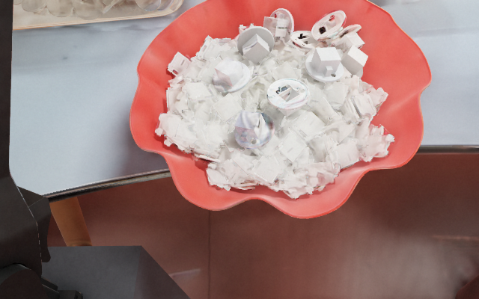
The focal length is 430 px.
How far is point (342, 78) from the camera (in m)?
0.356
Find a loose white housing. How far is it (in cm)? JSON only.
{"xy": [287, 92], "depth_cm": 33.8}
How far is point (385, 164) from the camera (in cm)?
30.1
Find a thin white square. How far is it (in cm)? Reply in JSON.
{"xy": [231, 143], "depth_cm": 33.8}
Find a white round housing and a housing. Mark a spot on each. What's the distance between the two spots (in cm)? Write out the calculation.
White round housing: at (333, 27), depth ≈ 37.4 cm
Housing: at (258, 40), depth ≈ 36.3 cm
Gap across the image ≈ 6.7 cm
Depth gap = 37.4 − 36.3 = 1.1 cm
Distance = √(gap across the image² + depth gap²) = √(6.7² + 1.1²) = 6.8 cm
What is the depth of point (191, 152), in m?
0.345
